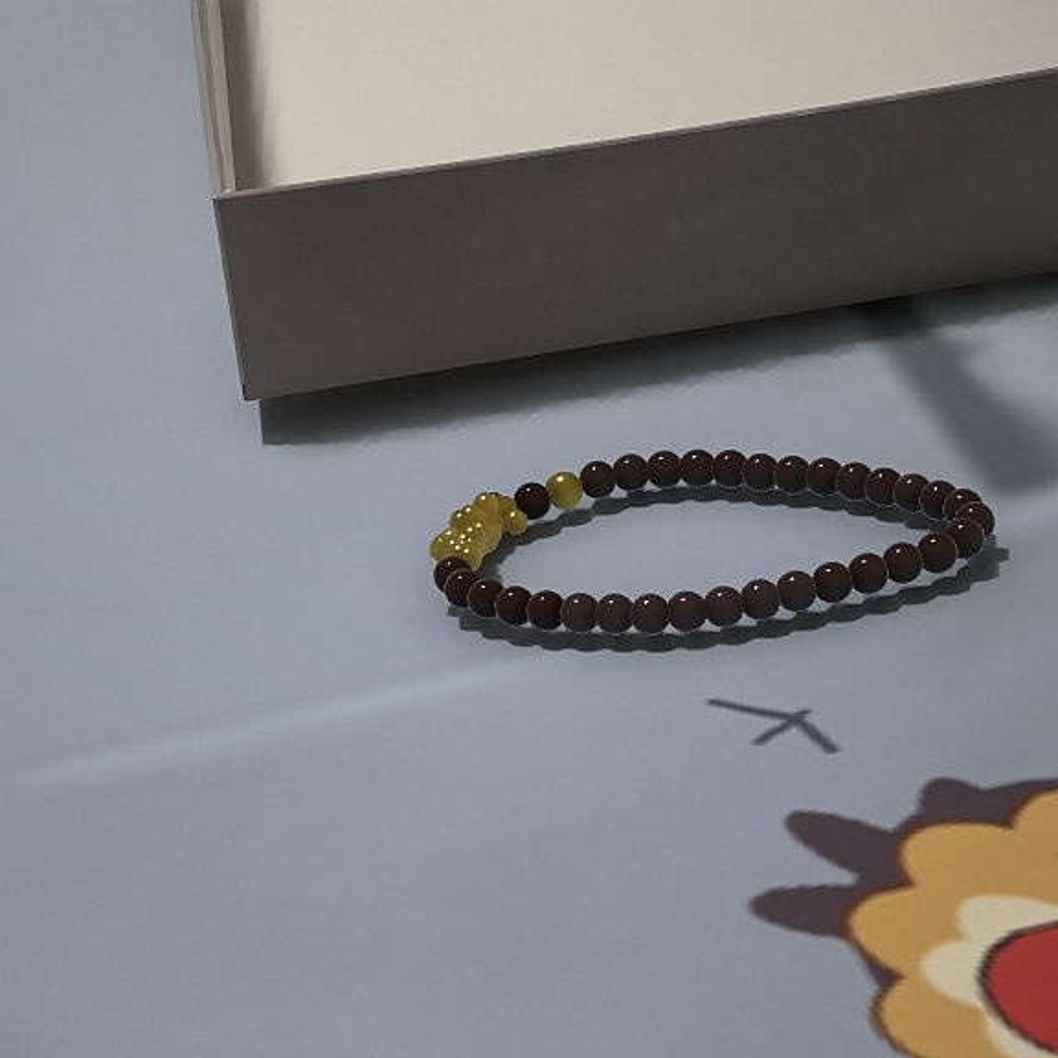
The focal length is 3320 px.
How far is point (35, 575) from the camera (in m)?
0.497
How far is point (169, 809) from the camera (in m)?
0.425
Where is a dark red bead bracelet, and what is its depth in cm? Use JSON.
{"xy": [827, 474], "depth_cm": 46.7}
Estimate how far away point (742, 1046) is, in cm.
35.2
